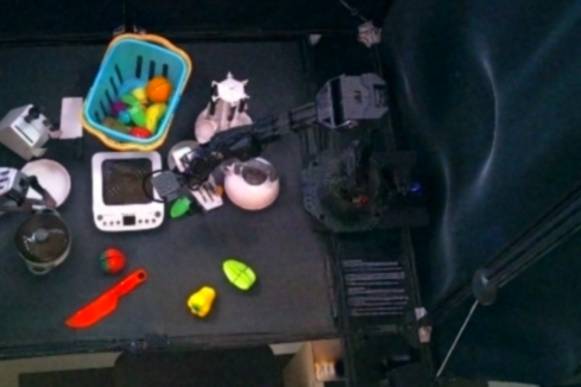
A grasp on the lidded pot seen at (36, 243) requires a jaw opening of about twelve centimetres.
